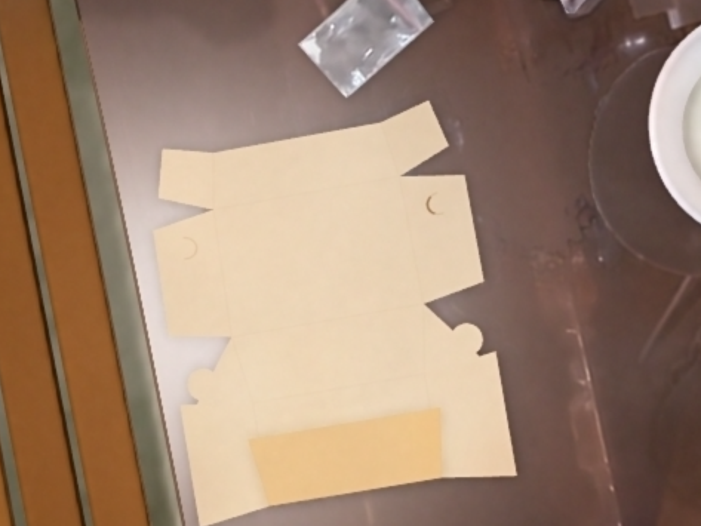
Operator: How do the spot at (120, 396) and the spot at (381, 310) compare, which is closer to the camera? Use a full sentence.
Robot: Of the spot at (120, 396) and the spot at (381, 310), the one in front from the camera's view is the spot at (381, 310).
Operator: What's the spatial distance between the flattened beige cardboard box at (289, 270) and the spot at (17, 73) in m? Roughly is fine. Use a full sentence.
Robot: The Euclidean distance from the flattened beige cardboard box at (289, 270) to the spot at (17, 73) measures 0.4 meters.
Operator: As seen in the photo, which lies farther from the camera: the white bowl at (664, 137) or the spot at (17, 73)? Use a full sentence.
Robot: Between the white bowl at (664, 137) and the spot at (17, 73), the more distant from the lens is the spot at (17, 73).
